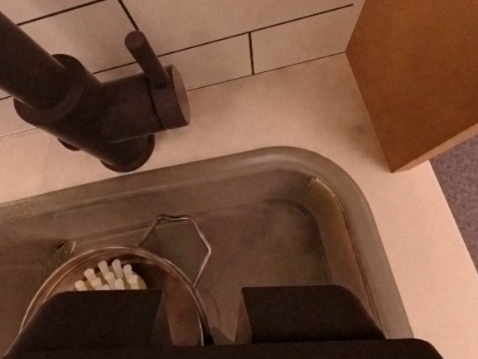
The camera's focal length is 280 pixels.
<question>What does the arm have to do, in the gripper's frame, to bring its fingertips to the tap lever?</question>
<answer>1.4 centimeters left, 11.6 centimeters up and 1.4 centimeters forward</answer>
